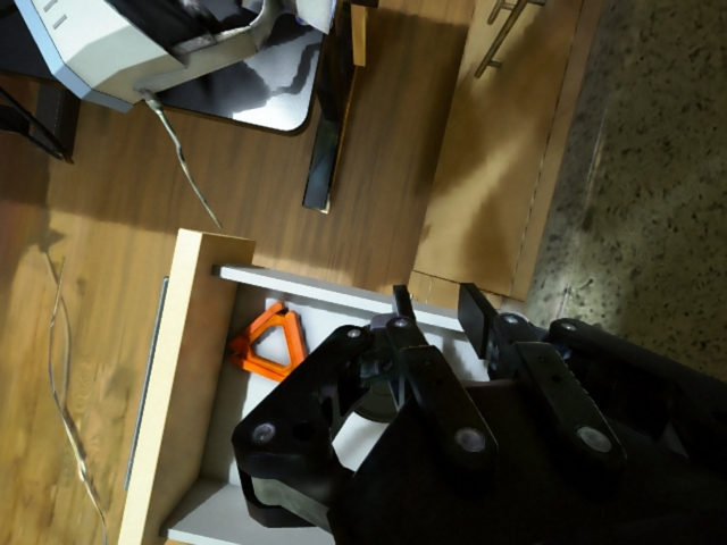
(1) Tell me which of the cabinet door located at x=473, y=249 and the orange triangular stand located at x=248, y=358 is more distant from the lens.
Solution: The cabinet door
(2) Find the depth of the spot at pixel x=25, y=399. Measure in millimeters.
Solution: 1086 mm
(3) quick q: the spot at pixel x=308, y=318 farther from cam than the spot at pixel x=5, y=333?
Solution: No
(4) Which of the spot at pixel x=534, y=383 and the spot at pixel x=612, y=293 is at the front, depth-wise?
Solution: The spot at pixel x=534, y=383
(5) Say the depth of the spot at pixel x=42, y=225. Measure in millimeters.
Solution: 1056 mm
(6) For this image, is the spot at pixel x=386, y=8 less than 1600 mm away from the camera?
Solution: Yes
